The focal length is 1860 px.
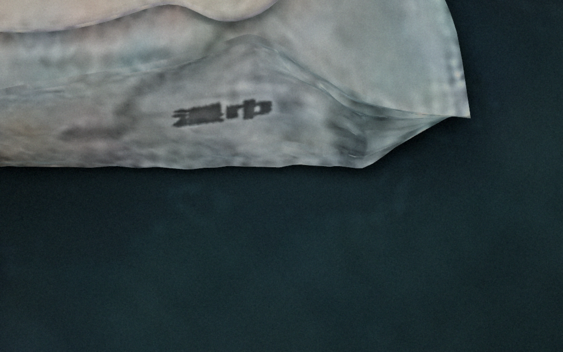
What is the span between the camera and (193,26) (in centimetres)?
46.6

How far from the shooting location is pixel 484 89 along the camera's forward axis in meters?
0.498

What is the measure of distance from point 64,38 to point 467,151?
0.362ft

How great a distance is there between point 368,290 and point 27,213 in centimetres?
9.8

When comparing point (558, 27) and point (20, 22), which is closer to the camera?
point (20, 22)

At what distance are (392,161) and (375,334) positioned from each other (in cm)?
4.7

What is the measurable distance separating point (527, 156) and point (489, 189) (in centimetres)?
1.3

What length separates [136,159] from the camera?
0.505m

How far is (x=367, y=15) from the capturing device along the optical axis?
47.2 centimetres

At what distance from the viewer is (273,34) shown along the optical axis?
1.520 feet

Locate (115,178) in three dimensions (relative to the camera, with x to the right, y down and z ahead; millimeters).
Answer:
(-46, 1, 511)

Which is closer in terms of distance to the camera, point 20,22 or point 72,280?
point 20,22

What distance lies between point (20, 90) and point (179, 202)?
0.059 m

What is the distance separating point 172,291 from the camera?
500 millimetres

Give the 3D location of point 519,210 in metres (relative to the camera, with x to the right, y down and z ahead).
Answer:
(0.062, 0.009, 0.488)

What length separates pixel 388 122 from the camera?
47.9 cm

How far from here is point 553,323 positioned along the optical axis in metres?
0.479

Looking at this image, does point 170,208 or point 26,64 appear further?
point 170,208

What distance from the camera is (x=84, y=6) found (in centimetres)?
46.6

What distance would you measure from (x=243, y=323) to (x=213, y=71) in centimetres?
6.9

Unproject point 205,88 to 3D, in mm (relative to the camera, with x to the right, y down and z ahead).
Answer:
(-19, -22, 476)
